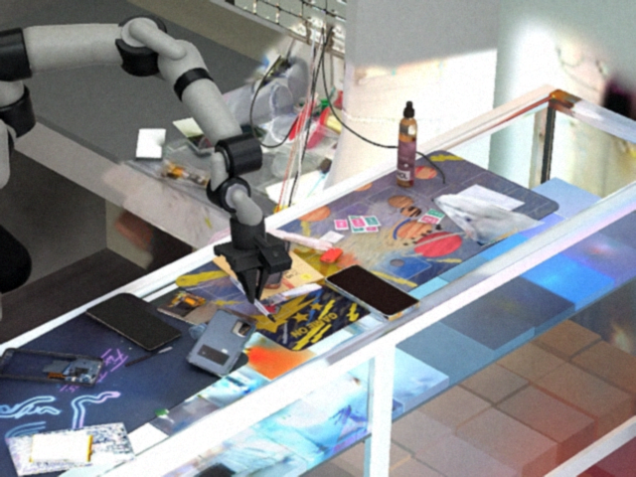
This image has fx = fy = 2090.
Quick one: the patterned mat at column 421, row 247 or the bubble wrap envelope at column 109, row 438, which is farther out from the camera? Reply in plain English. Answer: It would be the patterned mat.
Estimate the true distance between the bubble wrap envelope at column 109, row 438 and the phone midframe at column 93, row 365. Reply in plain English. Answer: Approximately 21 centimetres.
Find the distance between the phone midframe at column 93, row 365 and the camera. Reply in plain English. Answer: 332 centimetres from the camera.
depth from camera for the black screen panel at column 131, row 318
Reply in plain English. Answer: It's 343 centimetres away.
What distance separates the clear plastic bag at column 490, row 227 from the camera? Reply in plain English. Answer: Its depth is about 370 centimetres.
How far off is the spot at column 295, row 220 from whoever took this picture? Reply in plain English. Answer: About 373 centimetres.
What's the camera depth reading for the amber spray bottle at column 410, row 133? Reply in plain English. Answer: Close to 378 centimetres.
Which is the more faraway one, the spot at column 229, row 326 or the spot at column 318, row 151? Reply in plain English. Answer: The spot at column 318, row 151 is further away.
